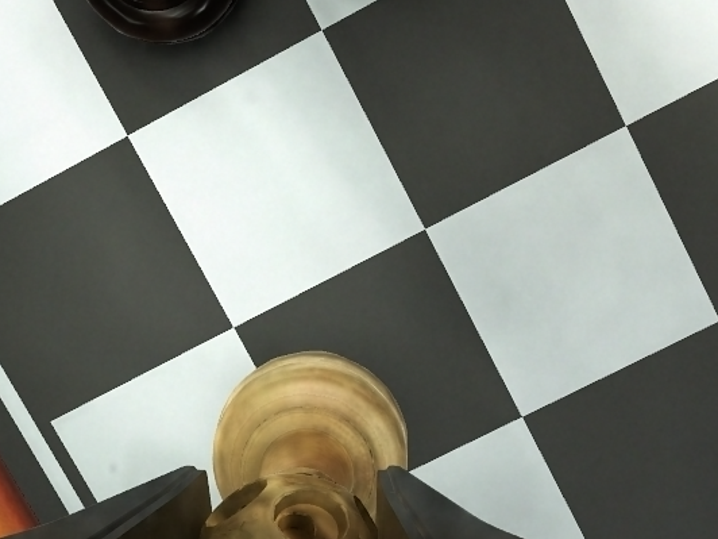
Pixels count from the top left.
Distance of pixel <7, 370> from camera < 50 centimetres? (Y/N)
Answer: Y
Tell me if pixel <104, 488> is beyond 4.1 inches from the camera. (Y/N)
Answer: Y
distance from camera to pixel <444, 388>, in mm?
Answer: 187 millimetres
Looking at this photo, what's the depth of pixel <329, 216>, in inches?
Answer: 7.2 inches
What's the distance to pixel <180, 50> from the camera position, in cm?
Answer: 18.0 centimetres
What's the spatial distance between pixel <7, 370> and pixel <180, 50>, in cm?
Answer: 6.8 centimetres
